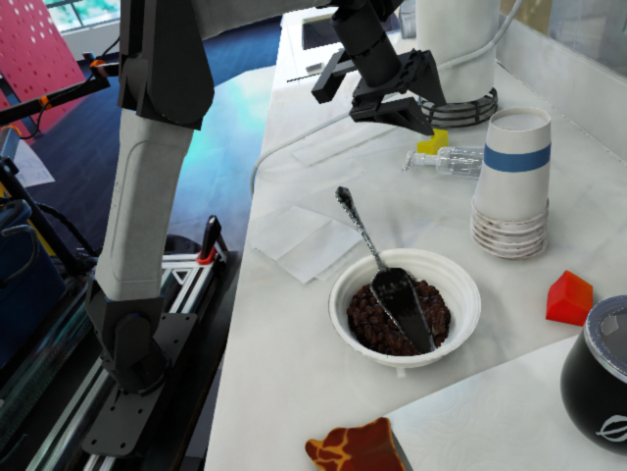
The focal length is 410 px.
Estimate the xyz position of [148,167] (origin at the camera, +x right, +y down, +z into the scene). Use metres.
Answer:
(-0.166, -0.068, 0.406)

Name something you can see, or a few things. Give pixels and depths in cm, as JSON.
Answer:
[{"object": "black tumbler", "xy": [595, 401], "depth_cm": 29.6}, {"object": "spatula", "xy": [404, 312], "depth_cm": 45.0}, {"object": "white bowl", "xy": [458, 283], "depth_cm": 43.9}, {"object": "white cable", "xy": [303, 134], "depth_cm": 78.8}]

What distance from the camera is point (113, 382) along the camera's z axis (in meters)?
0.59

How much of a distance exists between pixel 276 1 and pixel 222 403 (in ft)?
1.42

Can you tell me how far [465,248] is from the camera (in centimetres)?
54.5

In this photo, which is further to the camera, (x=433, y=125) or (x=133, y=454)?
(x=433, y=125)

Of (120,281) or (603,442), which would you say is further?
(120,281)

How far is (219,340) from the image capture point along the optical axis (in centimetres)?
62.8

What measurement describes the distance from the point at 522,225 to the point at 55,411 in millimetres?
680

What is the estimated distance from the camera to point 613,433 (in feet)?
0.97

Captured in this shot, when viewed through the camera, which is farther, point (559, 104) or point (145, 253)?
point (559, 104)

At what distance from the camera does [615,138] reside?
0.64 m

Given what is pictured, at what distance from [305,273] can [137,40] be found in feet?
1.10

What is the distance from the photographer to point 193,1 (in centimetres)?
36.8

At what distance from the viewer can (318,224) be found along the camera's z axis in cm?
64.2

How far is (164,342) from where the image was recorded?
1.856 ft

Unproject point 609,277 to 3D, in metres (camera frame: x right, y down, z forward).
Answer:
(0.341, 0.048, 0.465)

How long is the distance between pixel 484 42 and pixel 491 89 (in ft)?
0.42
